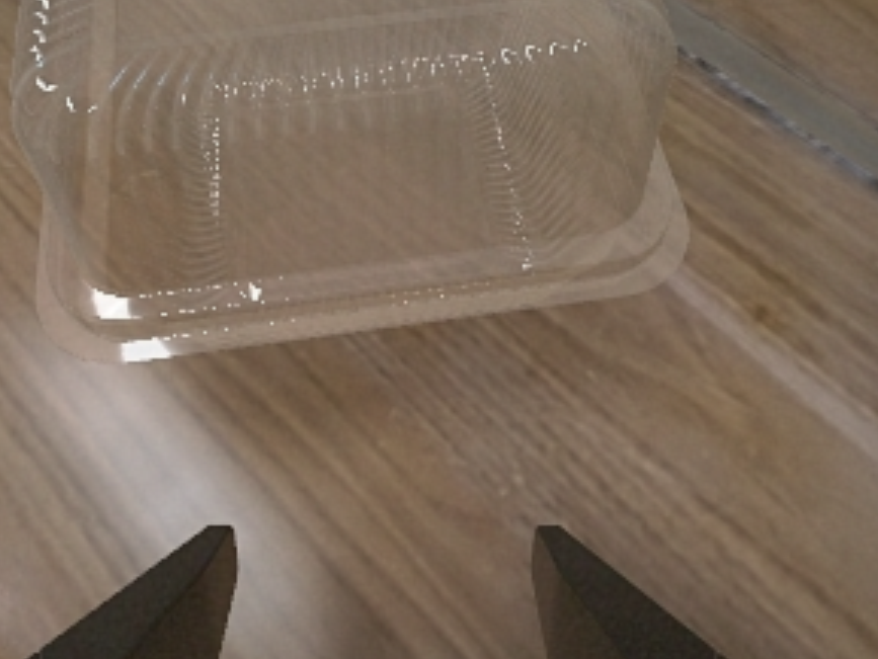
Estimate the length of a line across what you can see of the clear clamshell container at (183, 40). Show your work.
Actual size ≈ 9.6 cm
Opposite edges: (9, 92), (671, 20)
Size in pixels = √((671 - 9)² + (92 - 20)²) = 666 px
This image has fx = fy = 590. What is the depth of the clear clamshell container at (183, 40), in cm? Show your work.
Distance = focal length · actual size / size in pixels = 590 · 9.6 / 666 = 8.5 cm
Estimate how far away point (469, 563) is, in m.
0.14
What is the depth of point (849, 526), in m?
0.14
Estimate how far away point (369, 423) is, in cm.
15.3
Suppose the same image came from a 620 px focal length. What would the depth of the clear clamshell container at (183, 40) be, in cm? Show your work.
Distance = focal length · actual size / size in pixels = 620 · 9.6 / 666 = 8.9 cm
